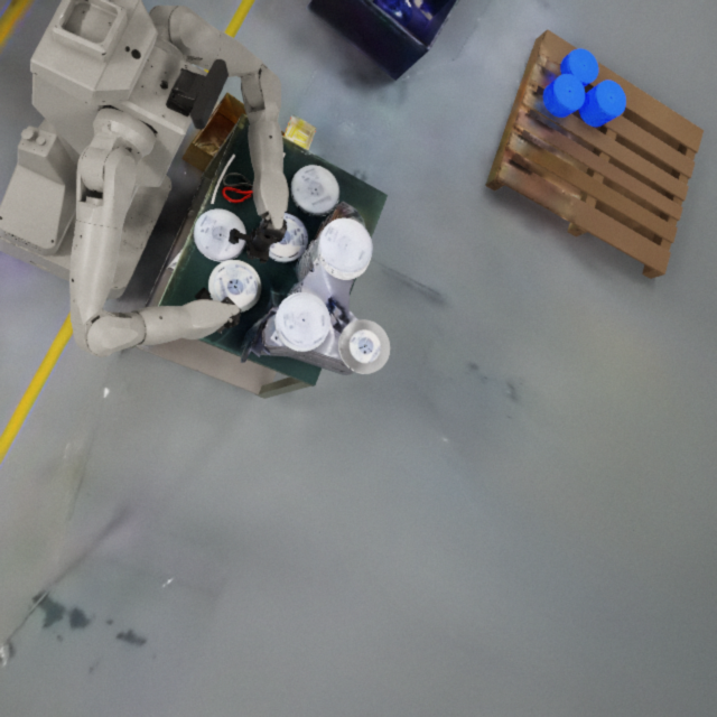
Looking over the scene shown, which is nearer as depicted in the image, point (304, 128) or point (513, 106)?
point (304, 128)

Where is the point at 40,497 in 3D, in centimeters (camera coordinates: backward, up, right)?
(-314.8, -52.3, -119.1)

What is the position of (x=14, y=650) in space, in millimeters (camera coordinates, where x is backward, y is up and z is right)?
(-3047, -1060, -1251)

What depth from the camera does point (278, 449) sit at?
11.525ft

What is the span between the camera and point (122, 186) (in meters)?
2.102

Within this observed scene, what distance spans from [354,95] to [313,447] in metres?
1.628

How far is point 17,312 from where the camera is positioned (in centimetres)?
320.4

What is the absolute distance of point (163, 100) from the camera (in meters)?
2.068

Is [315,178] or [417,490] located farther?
[417,490]

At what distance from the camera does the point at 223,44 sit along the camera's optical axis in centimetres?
234.2

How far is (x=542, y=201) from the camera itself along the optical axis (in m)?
4.053

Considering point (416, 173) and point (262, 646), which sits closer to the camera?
point (262, 646)

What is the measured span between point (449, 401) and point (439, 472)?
32.5 cm

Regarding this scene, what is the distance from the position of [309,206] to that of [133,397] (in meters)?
1.073

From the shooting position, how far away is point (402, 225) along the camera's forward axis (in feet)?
12.708

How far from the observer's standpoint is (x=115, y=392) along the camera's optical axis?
10.824 ft

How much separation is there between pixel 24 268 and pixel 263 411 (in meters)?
1.095
